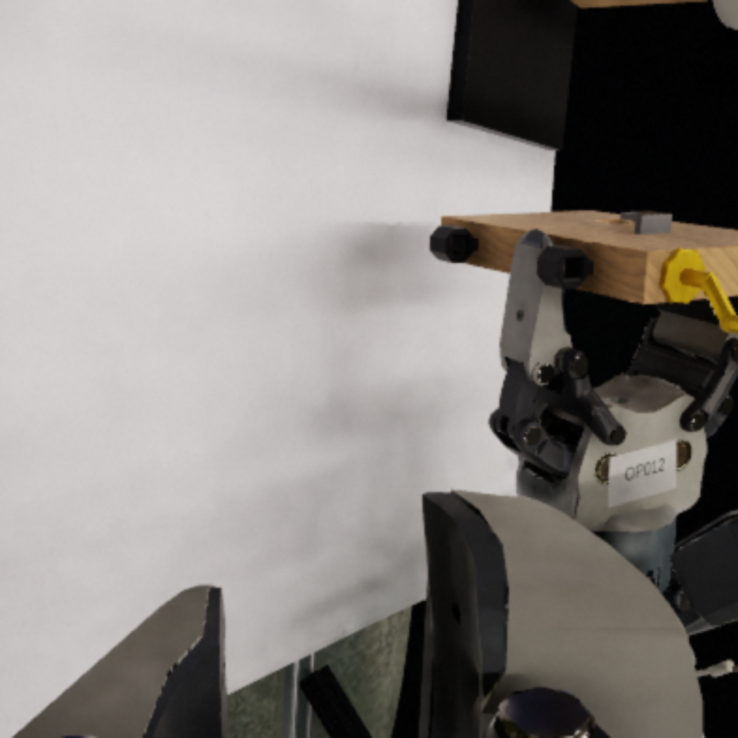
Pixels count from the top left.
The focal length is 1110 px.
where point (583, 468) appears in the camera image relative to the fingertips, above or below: Above.
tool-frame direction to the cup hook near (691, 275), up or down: Down.
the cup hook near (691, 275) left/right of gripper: Right.
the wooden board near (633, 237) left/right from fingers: 10.7 centimetres to the right.
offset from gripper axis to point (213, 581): 5.6 centimetres to the left; 16.0 centimetres down.
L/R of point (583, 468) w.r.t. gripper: Right.
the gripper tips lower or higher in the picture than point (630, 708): Higher.
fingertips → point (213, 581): 32.8 centimetres.
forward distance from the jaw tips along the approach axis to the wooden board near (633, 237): 27.3 centimetres.
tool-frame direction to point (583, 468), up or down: Down.
